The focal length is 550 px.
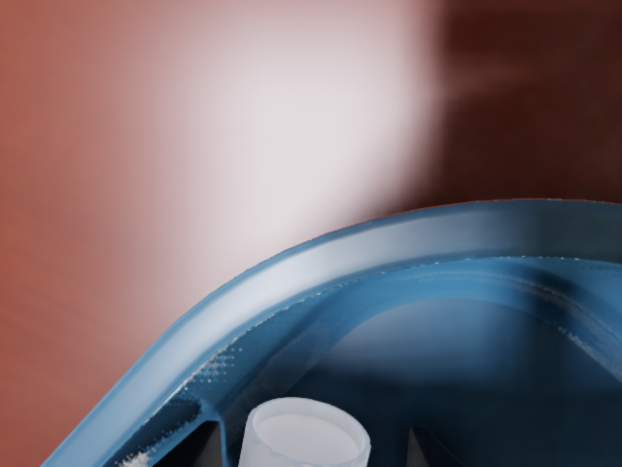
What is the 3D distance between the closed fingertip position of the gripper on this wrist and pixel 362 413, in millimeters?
12

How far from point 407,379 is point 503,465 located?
0.084 feet

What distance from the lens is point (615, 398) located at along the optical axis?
105 mm

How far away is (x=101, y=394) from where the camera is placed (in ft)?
0.42

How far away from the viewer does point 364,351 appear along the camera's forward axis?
11.2 centimetres

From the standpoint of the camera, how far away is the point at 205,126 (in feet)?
0.37

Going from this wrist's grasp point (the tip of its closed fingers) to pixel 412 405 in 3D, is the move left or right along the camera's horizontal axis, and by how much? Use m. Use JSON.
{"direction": "right", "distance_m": 0.020}

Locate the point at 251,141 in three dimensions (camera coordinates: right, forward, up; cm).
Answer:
(-1.2, 11.2, 1.9)

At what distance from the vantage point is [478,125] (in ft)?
0.34

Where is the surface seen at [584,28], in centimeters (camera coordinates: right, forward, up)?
(4.9, 9.9, 3.6)

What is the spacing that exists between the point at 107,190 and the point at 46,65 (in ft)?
0.10

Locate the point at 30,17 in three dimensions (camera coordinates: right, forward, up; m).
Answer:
(-0.059, 0.116, 0.045)

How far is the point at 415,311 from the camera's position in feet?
0.36

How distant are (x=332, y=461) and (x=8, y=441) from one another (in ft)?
0.28

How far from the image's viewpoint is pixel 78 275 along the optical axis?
4.88 inches

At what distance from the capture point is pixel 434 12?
0.10 meters

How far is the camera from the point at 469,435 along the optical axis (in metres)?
0.11

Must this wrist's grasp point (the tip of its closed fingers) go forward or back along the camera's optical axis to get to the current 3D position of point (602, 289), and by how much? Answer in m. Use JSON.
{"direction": "back", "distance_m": 0.026}

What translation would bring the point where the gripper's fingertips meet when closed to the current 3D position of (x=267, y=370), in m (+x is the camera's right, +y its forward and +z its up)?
(-0.010, 0.002, 0.015)

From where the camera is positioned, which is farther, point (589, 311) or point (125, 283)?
point (125, 283)

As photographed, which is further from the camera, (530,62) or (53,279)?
(53,279)

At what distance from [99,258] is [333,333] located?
5.4 centimetres

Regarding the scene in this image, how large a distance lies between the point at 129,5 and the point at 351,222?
0.06 meters

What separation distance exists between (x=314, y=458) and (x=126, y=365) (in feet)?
0.17
